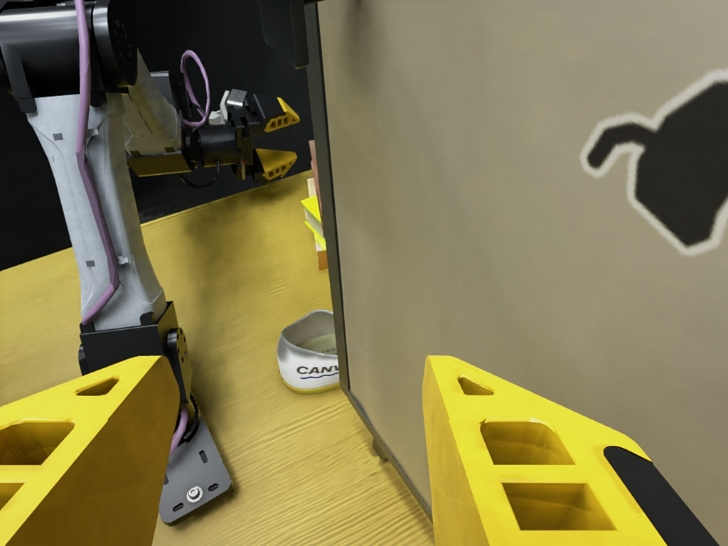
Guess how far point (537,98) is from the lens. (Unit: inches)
5.7 in
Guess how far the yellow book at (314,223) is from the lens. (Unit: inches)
29.1 in
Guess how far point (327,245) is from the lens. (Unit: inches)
13.9 in
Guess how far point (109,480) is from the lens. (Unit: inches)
3.1 in
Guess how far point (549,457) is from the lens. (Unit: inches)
3.1 in
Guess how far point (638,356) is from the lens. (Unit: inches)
5.9 in
